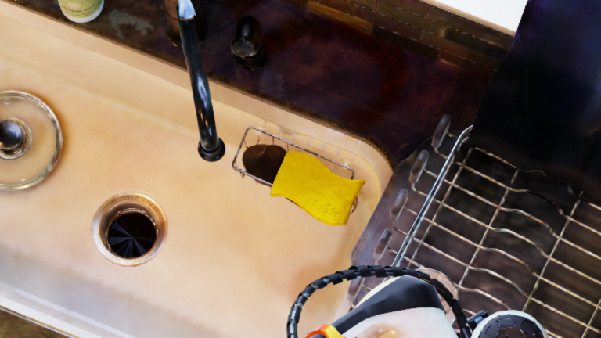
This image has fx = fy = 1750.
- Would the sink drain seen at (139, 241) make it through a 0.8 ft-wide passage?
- yep
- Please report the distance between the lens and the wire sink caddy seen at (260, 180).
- 8.2 ft
